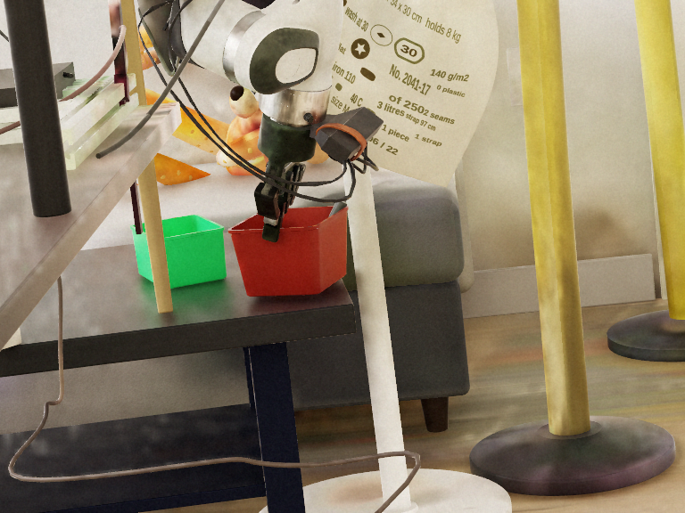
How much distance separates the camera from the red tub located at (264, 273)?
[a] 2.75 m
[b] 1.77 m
[a] 2.75 m
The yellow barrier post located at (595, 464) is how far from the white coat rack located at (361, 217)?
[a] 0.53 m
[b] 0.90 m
[a] 0.53 m
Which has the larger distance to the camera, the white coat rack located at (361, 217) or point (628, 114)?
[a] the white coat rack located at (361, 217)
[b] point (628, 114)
[b] point (628, 114)
